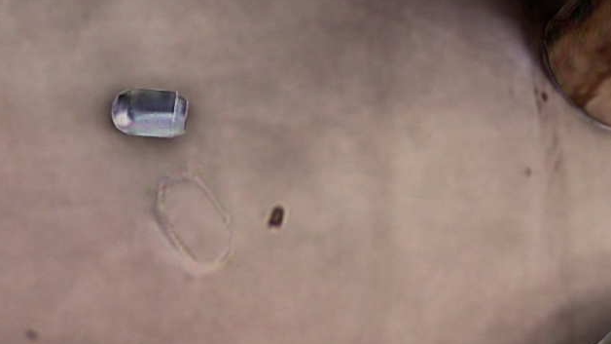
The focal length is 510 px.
What's the biggest dimension of the chrome wheel nut at (x=131, y=111)? Answer: 30 millimeters
Measure the width of the chrome wheel nut at (x=131, y=111) from the image. Answer: 19 millimeters
i need the depth for the chrome wheel nut at (x=131, y=111) Answer: 190 millimeters
